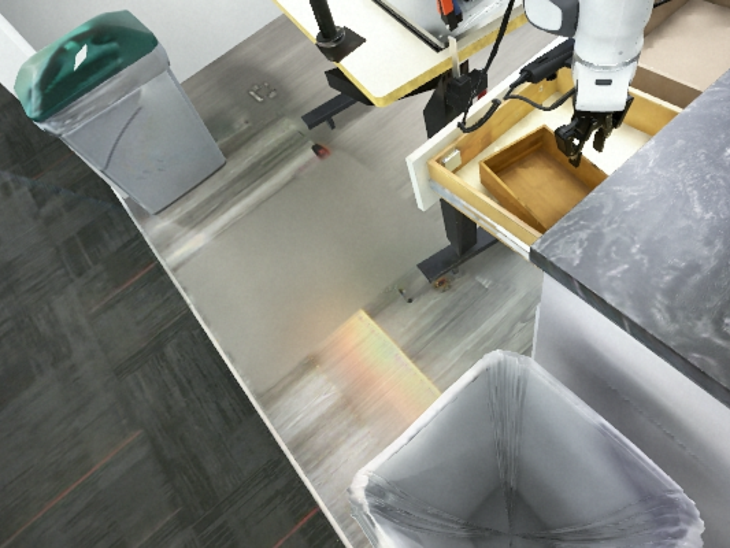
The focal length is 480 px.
Q1. How far off is the spot at pixel 488,422 from whoever took this picture? Report lengths in feet. Digits only.
A1. 3.3

Q2. depth of the spot at pixel 166,359
Report lengths in feet. Digits only.
A2. 6.2

Q3. I'd like to know how much farther the spot at pixel 112,407 is than the spot at pixel 466,229 from where the camera is. Report lengths in feet. Digits only.
A3. 1.0

Q4. Tell me whether the spot at pixel 144,136 is closer to the camera than the spot at pixel 514,276.
A4. No

Q5. What's the depth of the spot at pixel 433,215 in this frame? Report lengths in feet. Digits only.
A5. 6.3

Q6. Can you estimate how far the spot at pixel 112,407 is from the spot at pixel 466,229? Report lengths in feet. Digits only.
A6. 4.8

Q7. How far does the spot at pixel 433,215 sit from the spot at pixel 144,136? Report lengths in feet. Digits only.
A7. 4.1

